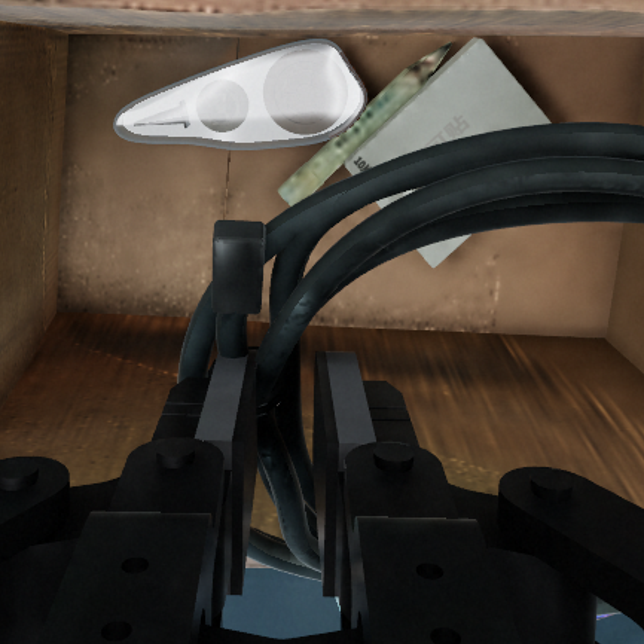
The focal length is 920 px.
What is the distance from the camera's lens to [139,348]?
0.343 m

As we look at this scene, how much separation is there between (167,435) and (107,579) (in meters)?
0.050

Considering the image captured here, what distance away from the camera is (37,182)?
315mm

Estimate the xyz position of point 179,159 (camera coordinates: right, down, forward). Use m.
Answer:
(-0.056, -0.063, 0.351)

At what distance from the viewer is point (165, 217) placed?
359mm

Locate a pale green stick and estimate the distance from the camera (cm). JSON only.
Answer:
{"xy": [357, 136], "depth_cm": 34.1}

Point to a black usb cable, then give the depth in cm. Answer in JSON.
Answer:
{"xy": [501, 176], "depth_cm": 12.9}

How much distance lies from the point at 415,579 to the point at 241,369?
0.217ft

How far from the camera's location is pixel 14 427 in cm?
28.3

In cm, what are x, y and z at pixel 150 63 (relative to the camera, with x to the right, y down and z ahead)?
(-6.6, -9.9, 33.9)

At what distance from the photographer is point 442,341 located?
367mm

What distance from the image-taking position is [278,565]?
0.627ft

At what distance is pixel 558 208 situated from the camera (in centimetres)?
13.4

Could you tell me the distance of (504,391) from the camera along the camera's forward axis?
1.068ft
